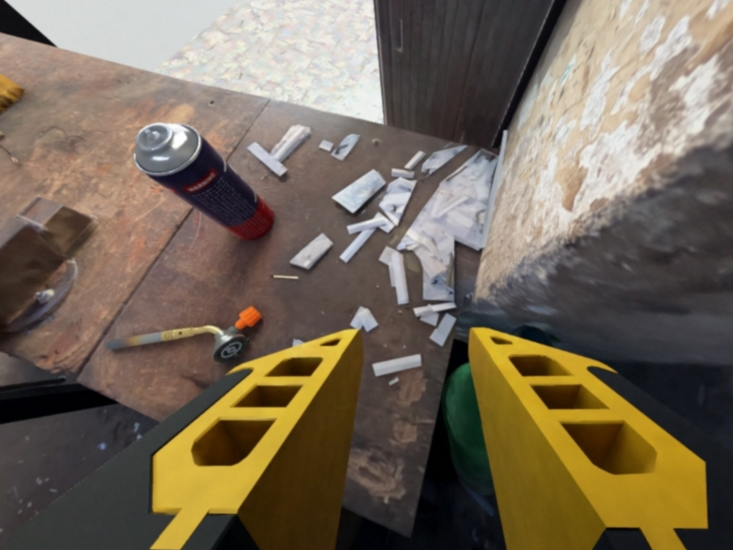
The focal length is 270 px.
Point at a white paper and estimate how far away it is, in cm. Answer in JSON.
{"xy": [356, 189], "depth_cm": 41.7}
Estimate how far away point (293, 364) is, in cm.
7.3
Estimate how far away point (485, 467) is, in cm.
32.6
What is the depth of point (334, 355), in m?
0.072
